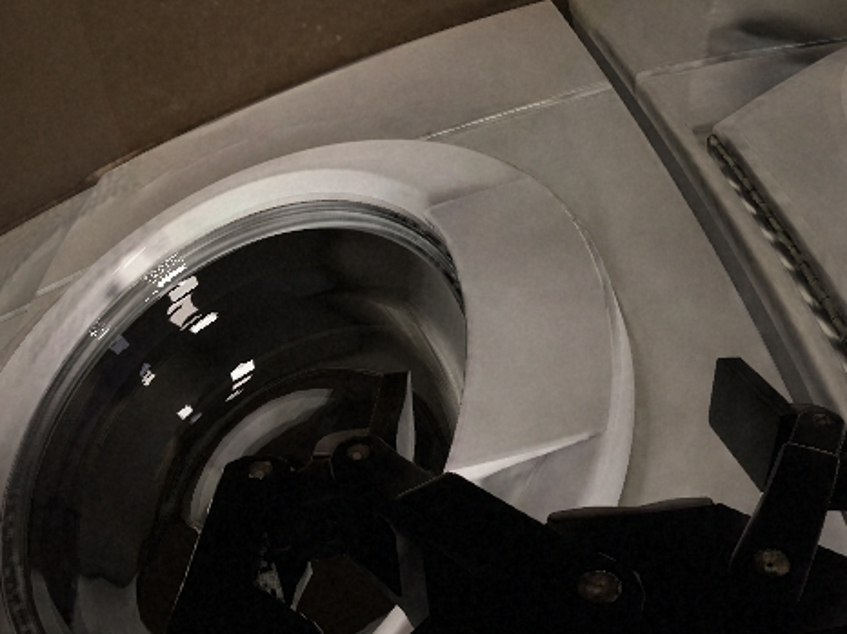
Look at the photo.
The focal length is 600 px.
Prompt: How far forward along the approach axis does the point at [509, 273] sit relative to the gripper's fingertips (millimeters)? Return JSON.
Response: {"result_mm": 127}

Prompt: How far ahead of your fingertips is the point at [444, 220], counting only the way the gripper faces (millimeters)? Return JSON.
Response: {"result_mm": 183}

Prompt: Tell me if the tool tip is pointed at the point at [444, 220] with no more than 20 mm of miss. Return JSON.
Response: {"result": false}

